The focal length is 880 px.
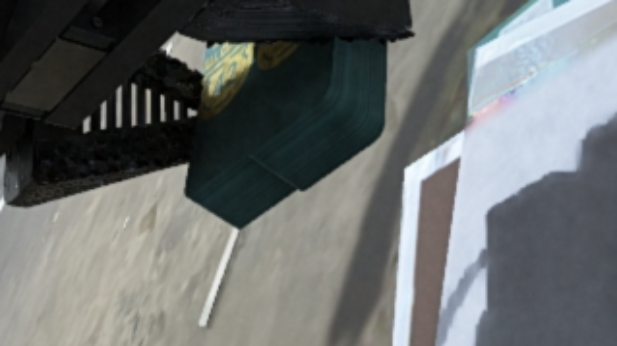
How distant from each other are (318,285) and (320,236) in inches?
1.20

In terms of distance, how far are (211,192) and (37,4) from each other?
94 millimetres

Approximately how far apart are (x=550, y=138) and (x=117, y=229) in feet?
1.819

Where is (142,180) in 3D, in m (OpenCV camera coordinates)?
(-0.147, 0.006, 0.812)

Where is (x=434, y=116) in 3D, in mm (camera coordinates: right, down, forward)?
(61, -27, 422)

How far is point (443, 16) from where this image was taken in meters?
0.455

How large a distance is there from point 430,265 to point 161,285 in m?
0.325

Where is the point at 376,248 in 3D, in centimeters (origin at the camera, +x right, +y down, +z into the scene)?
(3.2, 3.6, 41.8)

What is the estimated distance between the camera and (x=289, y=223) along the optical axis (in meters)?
0.513

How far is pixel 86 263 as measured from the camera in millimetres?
853

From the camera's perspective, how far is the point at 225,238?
1.922 feet

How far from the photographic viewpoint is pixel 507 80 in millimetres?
370

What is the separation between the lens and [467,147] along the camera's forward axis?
1.233ft

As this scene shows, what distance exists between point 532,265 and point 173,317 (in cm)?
34.8

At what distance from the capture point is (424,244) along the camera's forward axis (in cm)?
38.0

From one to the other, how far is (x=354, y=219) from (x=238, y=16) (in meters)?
0.270

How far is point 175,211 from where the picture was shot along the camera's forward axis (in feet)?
2.286

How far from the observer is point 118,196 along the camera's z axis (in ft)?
2.811
